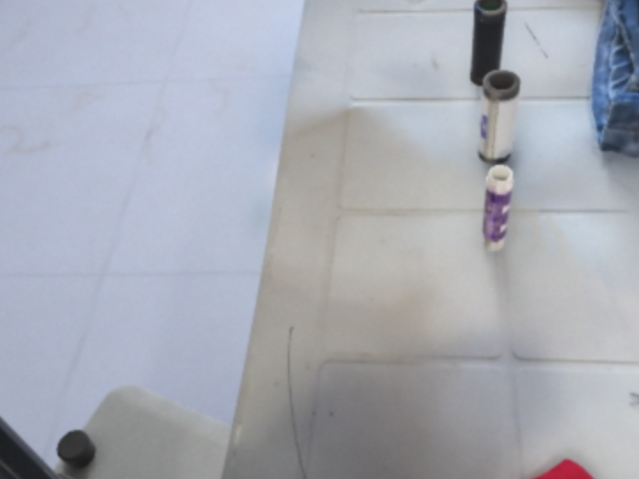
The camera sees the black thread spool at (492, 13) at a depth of 0.424 m.
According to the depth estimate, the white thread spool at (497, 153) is 0.420 m from the camera.
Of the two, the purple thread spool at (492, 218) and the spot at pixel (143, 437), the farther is the spot at pixel (143, 437).
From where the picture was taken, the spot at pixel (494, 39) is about 0.439 m away.
